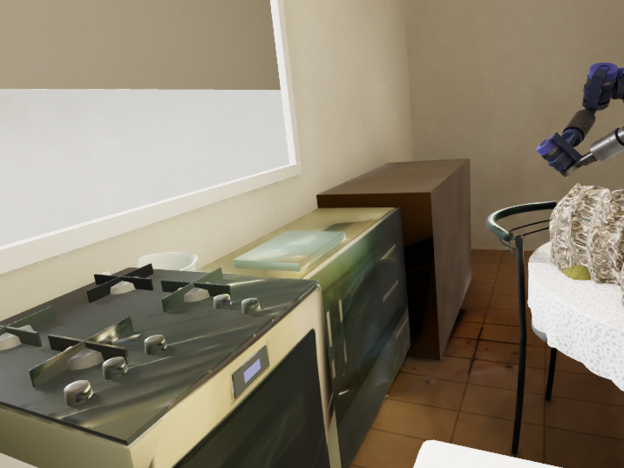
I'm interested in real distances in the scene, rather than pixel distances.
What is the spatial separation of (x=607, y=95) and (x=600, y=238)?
89.8cm

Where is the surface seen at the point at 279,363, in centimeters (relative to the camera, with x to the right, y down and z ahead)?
(-5.7, 22.6, 80.5)

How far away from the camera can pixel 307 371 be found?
901mm

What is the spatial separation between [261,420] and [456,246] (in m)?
2.102

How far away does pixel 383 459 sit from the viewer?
167.5cm

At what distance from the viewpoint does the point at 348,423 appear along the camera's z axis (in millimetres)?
1440

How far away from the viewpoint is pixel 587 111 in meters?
1.738

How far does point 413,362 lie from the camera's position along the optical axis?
7.493 ft

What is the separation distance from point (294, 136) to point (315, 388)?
4.392ft

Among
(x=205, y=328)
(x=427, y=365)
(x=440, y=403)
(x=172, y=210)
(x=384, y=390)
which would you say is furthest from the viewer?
(x=427, y=365)

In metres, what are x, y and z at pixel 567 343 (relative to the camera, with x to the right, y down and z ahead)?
(0.622, 0.267, 1.120)

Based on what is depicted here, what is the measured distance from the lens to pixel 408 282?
2208 mm

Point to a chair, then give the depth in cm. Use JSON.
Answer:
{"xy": [523, 350], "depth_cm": 150.3}

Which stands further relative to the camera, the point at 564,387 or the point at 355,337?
the point at 564,387

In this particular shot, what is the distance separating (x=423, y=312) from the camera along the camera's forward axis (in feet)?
7.288

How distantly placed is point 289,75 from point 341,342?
117.0 cm

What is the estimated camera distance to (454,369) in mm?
2185

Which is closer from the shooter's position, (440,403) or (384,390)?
(384,390)
